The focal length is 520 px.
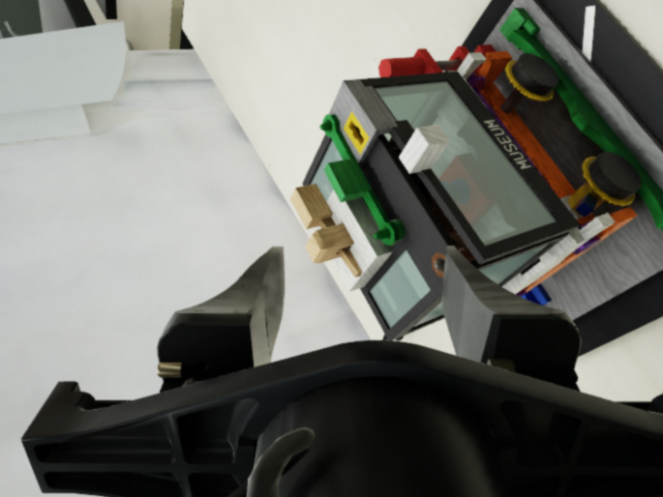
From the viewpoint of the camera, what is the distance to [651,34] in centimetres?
36.7

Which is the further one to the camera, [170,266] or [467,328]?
[170,266]

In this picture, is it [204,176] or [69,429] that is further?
[204,176]

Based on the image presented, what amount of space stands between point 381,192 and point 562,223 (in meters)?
0.12

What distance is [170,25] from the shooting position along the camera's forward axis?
118.1 centimetres

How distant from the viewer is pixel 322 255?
1.175 feet

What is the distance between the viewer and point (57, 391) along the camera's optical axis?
0.14 m

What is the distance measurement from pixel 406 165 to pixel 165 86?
829 mm

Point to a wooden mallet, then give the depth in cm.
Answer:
(313, 215), 36.7 cm

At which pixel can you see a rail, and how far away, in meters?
[605, 139], 0.383 meters

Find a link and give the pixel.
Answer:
(348, 181)

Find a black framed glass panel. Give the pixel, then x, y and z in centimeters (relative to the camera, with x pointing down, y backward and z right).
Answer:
(490,177), at (-4.6, -33.8, 10.3)

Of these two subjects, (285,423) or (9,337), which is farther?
(9,337)

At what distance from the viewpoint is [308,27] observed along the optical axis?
0.73 m

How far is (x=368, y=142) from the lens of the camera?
0.33 metres

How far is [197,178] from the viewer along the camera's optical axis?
0.88m

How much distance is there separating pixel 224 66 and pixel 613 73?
0.76 meters

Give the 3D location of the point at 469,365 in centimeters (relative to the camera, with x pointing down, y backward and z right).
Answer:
(2.6, -11.4, 3.0)

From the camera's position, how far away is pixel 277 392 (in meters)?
0.11

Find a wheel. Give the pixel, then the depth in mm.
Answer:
(612, 167), 363 mm

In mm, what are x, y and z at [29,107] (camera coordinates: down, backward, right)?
(-229, -858, -490)
